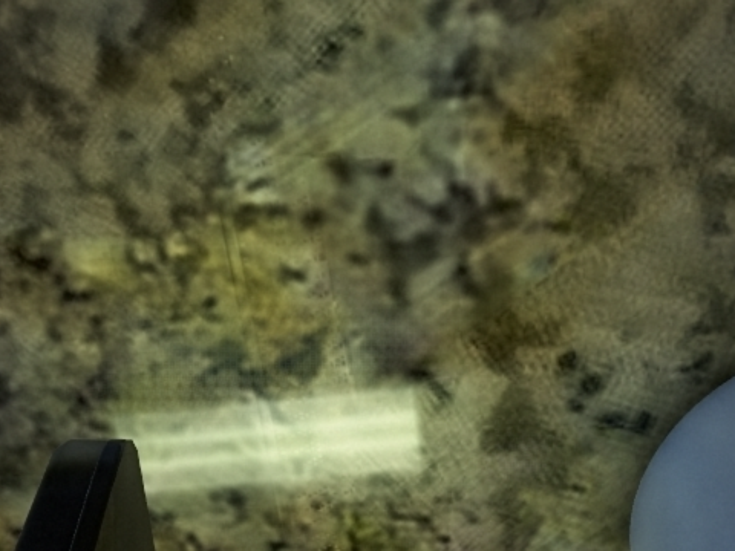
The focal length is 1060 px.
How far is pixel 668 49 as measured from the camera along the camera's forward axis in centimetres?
15.3

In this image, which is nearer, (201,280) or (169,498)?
(201,280)

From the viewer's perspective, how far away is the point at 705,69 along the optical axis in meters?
0.154

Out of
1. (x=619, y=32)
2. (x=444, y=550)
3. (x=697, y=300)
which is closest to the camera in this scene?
(x=619, y=32)

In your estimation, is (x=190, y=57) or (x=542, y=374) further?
(x=542, y=374)

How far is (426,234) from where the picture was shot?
16.7 cm

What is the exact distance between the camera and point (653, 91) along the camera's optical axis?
156mm

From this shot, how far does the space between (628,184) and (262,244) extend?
0.189 feet

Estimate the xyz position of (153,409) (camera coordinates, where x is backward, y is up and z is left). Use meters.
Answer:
(-0.183, -0.023, 0.037)

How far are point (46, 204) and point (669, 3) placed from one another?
98 mm

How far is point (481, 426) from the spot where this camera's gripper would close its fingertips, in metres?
0.082

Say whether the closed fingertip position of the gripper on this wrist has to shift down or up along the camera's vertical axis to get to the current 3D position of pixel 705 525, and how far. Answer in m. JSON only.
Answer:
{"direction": "down", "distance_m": 0.018}

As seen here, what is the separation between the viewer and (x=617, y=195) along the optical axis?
0.164m

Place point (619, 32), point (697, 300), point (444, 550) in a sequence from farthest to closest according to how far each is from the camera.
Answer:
1. point (444, 550)
2. point (697, 300)
3. point (619, 32)

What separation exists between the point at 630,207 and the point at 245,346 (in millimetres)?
66

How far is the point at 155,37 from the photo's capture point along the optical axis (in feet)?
0.501

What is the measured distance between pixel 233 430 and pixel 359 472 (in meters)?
0.024

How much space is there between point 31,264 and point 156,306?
0.021 m

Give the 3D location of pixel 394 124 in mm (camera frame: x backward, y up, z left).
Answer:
(-159, 23, -4)

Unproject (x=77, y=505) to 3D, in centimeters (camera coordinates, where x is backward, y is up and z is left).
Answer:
(-8.3, -1.8, 2.2)

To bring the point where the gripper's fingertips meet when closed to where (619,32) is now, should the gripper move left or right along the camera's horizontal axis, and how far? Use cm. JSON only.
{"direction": "right", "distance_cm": 2.2}

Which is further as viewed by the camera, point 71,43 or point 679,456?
point 679,456

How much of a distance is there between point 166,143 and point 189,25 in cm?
1.9

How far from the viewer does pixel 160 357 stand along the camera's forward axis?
7.01 inches

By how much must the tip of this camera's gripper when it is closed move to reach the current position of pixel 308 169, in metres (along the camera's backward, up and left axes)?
(-0.060, 0.035, 0.023)

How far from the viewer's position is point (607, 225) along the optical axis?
6.54 inches

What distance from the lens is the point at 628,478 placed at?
0.621 feet
